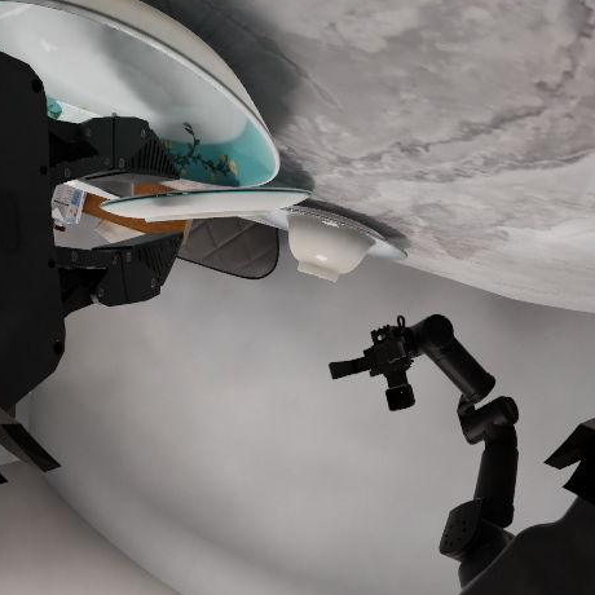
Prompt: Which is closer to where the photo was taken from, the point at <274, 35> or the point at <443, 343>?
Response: The point at <274, 35>

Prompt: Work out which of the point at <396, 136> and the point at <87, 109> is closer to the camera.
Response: The point at <396, 136>

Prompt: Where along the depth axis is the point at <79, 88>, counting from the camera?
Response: Around 147 mm

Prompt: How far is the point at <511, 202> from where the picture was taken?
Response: Around 158 mm

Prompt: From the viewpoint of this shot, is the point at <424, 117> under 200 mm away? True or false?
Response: True

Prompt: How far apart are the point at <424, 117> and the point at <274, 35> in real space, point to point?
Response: Around 67 mm

